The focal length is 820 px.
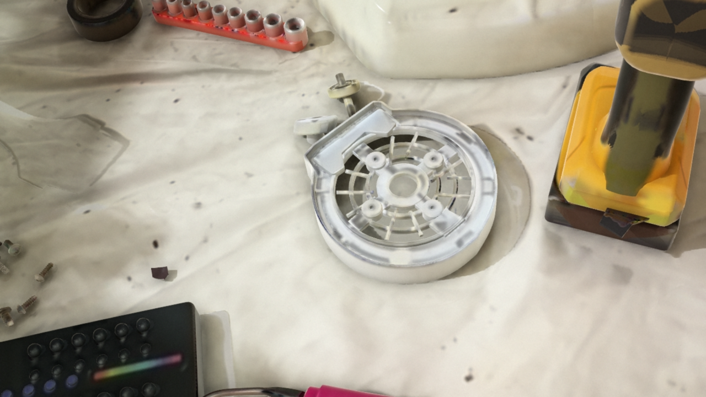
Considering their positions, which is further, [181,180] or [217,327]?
[181,180]

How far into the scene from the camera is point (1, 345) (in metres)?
0.459

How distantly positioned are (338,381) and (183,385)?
0.083 metres

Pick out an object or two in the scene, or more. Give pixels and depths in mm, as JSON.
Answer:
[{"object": "yellow cordless drill", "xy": [643, 171], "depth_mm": 432}, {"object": "white round motor grille", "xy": [426, 261], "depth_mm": 467}, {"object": "red socket rail", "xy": [179, 21], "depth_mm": 607}, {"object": "black tape roll", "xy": [112, 27], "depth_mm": 602}]

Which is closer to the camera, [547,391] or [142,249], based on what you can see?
[547,391]

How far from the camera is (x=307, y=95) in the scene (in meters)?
0.566

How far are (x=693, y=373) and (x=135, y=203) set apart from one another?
13.52 inches

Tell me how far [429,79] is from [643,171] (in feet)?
0.586

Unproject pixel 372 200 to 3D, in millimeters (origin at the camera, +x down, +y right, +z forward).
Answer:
(1, 11, 490)

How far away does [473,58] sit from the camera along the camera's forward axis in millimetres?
547

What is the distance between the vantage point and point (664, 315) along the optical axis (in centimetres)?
45.4

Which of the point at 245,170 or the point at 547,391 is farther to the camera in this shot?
the point at 245,170

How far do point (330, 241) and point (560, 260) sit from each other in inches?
5.26

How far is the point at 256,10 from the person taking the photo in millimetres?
588

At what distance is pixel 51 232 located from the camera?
52.2 centimetres

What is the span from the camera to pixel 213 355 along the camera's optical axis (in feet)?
1.525

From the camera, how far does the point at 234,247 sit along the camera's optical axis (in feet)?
1.649

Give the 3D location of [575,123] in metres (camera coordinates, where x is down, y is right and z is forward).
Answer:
(-0.043, 0.128, 0.475)
